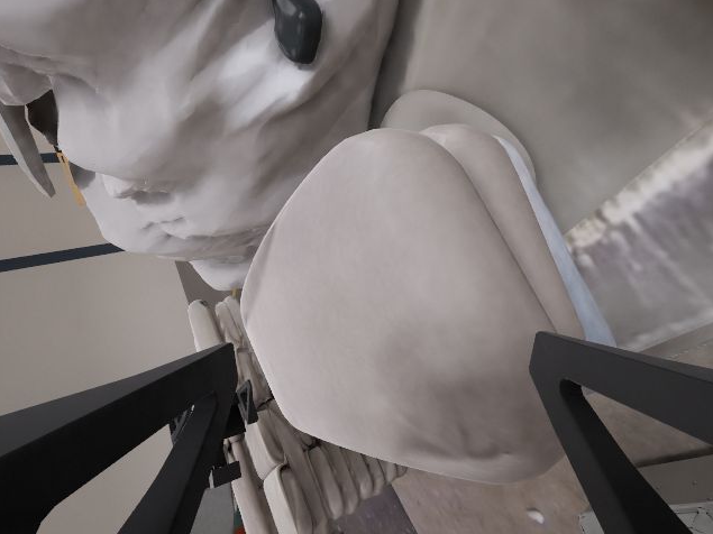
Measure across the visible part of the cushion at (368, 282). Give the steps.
Actual size ~ 19.6 cm
Opposite edges: (307, 175), (482, 482)
Apparent size = sqrt((482 - 307)**2 + (482 - 175)**2) = 353 px
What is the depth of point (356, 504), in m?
1.05
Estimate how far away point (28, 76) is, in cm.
25.1
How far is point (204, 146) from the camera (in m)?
0.30
